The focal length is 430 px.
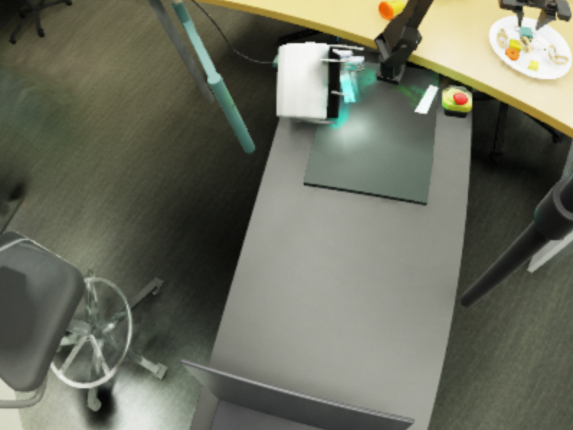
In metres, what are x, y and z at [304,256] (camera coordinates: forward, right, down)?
(0.922, 0.039, 0.090)

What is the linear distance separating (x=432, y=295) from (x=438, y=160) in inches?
12.44

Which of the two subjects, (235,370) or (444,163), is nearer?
(235,370)

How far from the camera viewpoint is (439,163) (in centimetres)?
95.1

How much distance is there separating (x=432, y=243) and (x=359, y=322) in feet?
0.758

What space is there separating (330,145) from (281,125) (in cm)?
14.6

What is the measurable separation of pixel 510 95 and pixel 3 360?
1575mm

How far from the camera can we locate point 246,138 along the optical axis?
0.985 metres

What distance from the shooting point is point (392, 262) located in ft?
2.898

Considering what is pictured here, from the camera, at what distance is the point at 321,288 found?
88.8 cm

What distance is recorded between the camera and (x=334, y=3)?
109.7 centimetres

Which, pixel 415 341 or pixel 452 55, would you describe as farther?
pixel 452 55

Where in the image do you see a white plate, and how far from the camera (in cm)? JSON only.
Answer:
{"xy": [549, 36], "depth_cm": 92.9}

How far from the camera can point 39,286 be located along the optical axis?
113.1 cm

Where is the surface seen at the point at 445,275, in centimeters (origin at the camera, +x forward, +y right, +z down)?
(85.2, 33.5, 12.1)

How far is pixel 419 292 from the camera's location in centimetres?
84.9

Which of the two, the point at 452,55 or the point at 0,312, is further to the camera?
the point at 0,312

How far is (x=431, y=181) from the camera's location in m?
0.937
